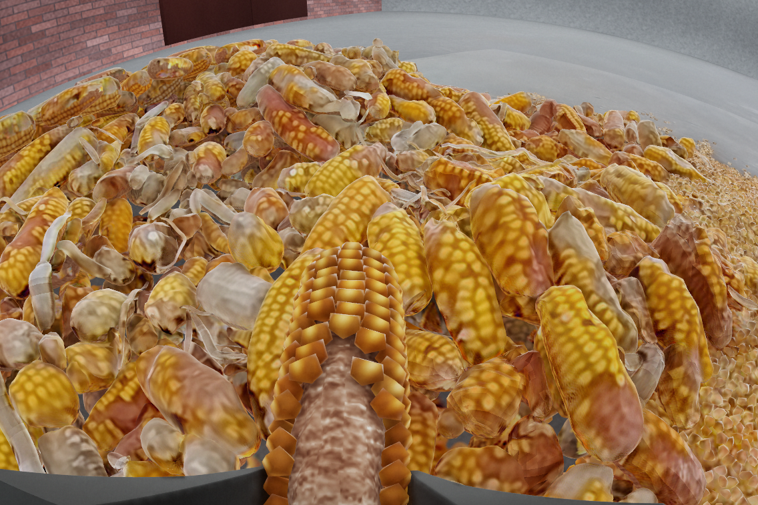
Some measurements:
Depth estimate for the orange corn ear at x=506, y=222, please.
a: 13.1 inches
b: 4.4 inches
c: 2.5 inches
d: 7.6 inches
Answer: d
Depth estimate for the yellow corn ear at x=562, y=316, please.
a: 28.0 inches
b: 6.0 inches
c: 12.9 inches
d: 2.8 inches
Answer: b
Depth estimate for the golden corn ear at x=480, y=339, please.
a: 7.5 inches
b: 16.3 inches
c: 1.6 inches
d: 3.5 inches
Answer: a
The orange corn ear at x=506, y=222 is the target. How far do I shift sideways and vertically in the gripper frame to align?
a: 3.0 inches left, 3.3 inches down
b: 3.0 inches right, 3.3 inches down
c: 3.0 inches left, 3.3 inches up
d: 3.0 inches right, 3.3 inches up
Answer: d
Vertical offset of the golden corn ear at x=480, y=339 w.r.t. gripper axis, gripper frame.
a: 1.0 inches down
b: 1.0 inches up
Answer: b
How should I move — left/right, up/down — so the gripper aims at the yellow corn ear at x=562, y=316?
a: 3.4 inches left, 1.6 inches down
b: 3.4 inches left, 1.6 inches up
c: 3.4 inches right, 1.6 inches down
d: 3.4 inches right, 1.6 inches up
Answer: d
